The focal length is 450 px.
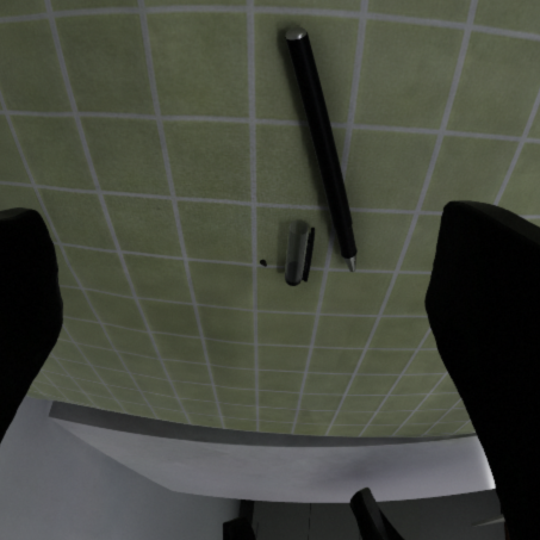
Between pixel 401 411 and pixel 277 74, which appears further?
pixel 401 411

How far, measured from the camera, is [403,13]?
0.13 m

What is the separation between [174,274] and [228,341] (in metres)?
0.08

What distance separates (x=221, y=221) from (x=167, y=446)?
52.4cm

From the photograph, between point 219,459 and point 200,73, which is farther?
point 219,459

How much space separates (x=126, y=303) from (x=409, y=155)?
0.676ft

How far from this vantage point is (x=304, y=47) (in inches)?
5.41

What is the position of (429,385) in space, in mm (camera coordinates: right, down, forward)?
(139, 107, 379)

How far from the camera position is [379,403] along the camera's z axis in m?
0.42

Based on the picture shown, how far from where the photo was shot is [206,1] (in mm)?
133

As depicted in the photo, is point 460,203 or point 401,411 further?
point 401,411

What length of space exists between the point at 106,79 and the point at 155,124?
28mm

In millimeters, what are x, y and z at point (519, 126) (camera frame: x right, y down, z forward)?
(106, -55, 163)

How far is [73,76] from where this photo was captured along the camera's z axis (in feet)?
0.53

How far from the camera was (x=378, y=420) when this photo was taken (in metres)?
0.46

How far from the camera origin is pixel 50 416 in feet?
2.06

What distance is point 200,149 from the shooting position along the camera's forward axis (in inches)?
7.35
